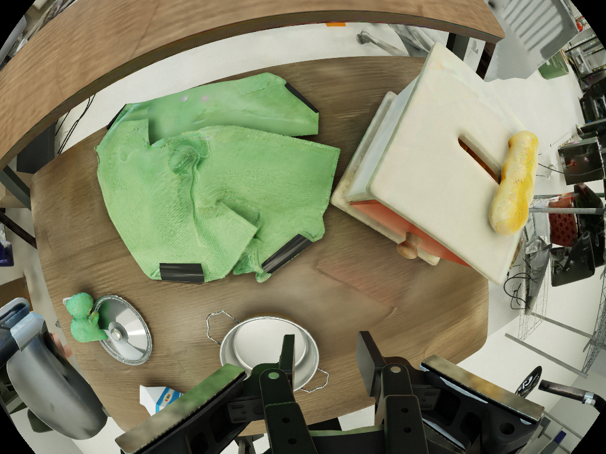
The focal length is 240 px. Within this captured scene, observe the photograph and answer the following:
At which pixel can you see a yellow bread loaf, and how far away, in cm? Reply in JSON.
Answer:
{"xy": [525, 148], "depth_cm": 12.7}

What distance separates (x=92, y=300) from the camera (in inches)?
8.27

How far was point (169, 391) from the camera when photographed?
22.2 cm

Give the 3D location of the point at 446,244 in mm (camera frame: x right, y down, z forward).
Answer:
(95, 12, 141)

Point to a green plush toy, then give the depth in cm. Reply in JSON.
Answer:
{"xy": [83, 325], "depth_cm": 18.8}

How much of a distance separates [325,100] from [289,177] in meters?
0.10

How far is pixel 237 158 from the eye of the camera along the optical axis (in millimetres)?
206

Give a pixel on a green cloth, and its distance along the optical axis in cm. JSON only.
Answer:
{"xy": [163, 191], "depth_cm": 20.6}

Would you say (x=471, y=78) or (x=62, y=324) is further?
(x=62, y=324)

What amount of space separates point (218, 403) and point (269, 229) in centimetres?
17.5

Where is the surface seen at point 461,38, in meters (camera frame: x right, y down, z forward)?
(0.206, -0.245, 0.197)

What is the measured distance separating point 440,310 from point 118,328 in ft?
1.31

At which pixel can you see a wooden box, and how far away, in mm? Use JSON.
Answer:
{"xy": [406, 159], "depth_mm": 135}

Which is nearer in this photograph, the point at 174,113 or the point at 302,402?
the point at 174,113

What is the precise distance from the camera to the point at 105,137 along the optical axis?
200 mm

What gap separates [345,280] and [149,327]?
232 millimetres

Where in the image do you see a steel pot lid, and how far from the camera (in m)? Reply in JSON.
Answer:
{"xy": [123, 317], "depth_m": 0.216}

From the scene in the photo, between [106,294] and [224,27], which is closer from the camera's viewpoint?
[224,27]

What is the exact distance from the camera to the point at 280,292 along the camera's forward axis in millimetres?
240

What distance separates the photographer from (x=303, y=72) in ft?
0.76

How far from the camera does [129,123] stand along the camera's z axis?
0.653 feet

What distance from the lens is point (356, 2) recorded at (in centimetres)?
10.9
